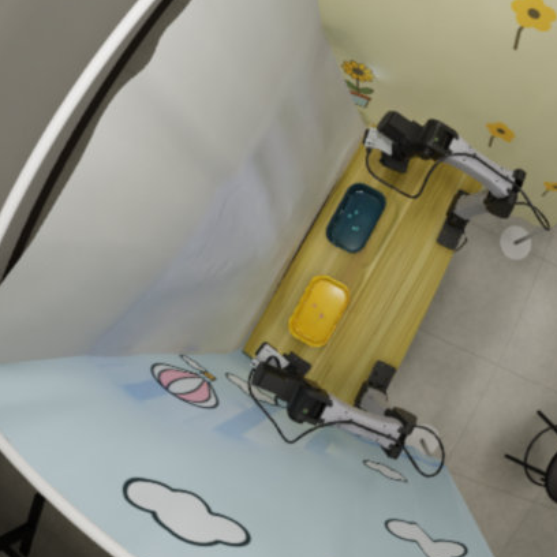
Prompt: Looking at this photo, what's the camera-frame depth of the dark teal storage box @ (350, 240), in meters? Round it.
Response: About 1.4 m from the camera.

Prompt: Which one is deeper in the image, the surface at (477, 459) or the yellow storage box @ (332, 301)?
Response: The surface at (477, 459).

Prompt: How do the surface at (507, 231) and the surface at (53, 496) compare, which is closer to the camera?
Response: The nearer one is the surface at (53, 496).

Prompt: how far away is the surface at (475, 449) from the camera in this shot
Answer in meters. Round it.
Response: The surface at (475, 449) sits about 1.9 m away.

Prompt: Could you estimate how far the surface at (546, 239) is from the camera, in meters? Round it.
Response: The surface at (546, 239) sits about 1.9 m away.

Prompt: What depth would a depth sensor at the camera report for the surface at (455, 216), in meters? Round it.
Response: About 1.2 m from the camera.

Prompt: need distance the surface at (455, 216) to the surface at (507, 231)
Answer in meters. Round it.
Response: About 1.0 m.

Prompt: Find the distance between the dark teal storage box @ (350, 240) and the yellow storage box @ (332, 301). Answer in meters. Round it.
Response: Straight line: 0.2 m.

